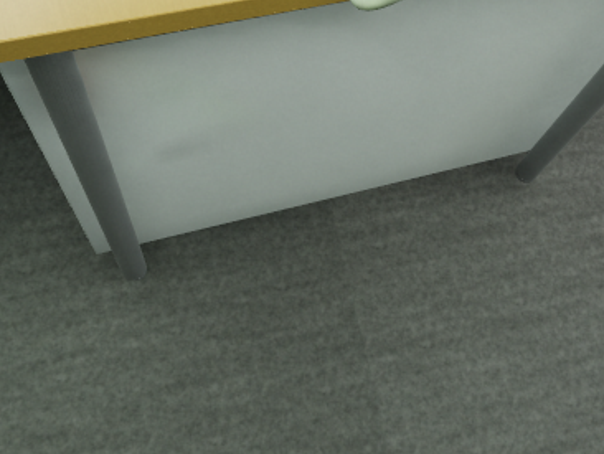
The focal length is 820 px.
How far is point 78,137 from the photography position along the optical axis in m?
0.902

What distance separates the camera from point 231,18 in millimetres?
727

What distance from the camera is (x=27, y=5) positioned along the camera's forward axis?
0.685 m

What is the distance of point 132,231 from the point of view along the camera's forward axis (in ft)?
4.204

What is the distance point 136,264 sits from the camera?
4.624 feet

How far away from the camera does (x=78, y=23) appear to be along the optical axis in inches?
26.90

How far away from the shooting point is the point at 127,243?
1292 mm

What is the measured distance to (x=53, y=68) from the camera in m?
0.756

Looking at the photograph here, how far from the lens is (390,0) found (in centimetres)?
69.0
